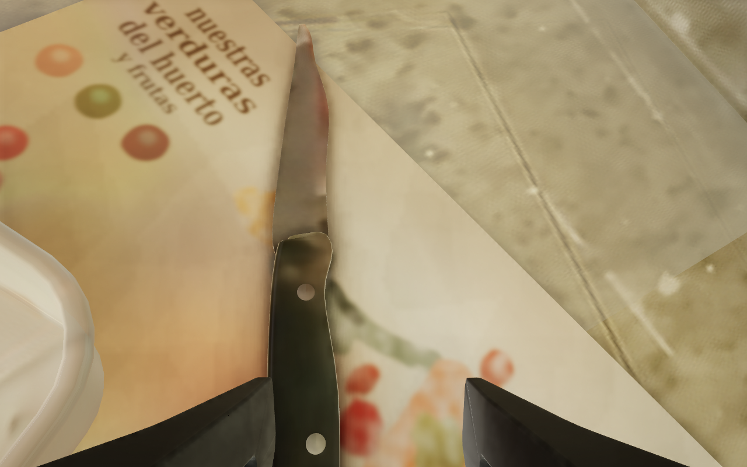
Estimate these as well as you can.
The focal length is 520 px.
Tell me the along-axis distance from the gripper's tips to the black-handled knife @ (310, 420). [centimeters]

4.1 centimeters.

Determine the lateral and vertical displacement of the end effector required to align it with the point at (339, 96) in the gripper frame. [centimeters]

1.3 centimeters to the left; 5.3 centimeters up.

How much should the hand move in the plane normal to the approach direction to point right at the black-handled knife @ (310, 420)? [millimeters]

17 millimeters to the left; 32 millimeters down.

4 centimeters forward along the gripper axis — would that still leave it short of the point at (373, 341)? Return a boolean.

True

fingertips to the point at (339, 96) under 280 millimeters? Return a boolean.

True

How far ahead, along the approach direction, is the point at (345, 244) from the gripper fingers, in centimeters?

9.3 centimeters.

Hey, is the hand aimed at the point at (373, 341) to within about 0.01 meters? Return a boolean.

False

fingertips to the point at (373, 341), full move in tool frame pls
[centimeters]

0.1 centimeters to the right; 2.4 centimeters down; 7.2 centimeters forward.

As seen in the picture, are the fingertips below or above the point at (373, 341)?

Below.

